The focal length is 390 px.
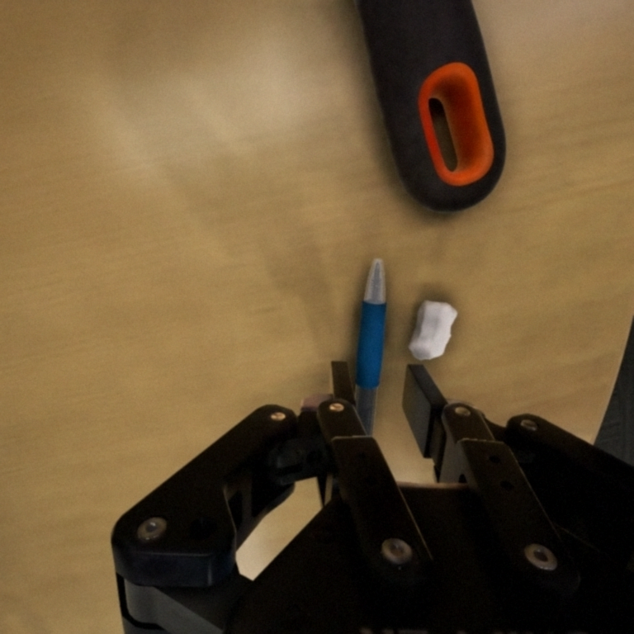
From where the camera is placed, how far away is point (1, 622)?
230mm

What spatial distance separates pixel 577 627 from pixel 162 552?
0.072m

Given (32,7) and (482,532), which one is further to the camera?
(32,7)

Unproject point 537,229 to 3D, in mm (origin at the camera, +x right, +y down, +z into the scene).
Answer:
(94, -37, 165)

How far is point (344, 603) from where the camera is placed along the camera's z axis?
0.066 metres

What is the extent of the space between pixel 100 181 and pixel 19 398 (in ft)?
0.368

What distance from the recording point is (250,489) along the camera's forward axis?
103mm

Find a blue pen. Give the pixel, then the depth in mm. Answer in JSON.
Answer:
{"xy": [366, 369], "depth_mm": 171}

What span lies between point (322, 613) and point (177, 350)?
13.7 centimetres

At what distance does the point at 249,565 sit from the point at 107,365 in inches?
5.39

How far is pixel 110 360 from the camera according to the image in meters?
0.181

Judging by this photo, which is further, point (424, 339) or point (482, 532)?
point (424, 339)

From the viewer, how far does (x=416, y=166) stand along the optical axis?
0.135 m

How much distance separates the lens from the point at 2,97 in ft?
0.487

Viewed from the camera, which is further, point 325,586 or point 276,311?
point 276,311

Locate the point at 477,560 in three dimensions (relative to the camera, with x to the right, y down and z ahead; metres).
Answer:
(0.031, 0.047, 0.075)

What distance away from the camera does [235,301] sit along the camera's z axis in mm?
173

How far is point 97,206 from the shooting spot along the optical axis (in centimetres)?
16.1
